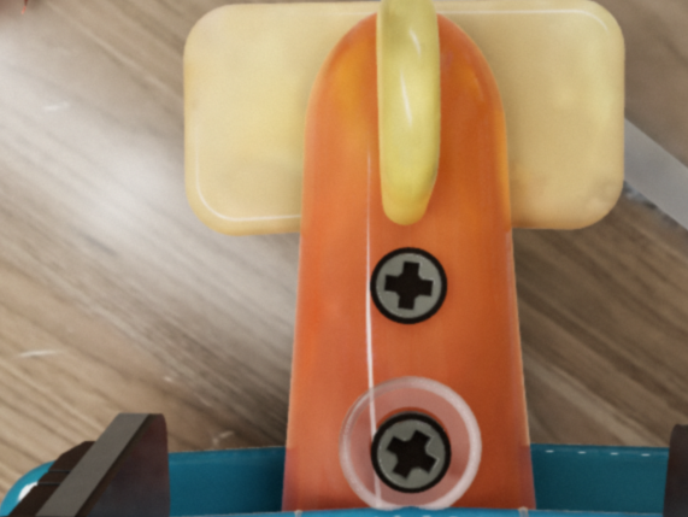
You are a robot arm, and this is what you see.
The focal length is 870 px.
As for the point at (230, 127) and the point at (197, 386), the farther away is the point at (197, 386).
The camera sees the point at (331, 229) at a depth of 0.202 m.
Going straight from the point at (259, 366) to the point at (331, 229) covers 0.128 m.
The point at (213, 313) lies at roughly 0.314 m from the camera.
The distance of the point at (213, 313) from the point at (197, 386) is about 0.028 m.
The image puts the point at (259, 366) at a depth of 0.318 m.
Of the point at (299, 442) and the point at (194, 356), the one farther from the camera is the point at (194, 356).
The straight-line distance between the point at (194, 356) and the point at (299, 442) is 0.118 m.
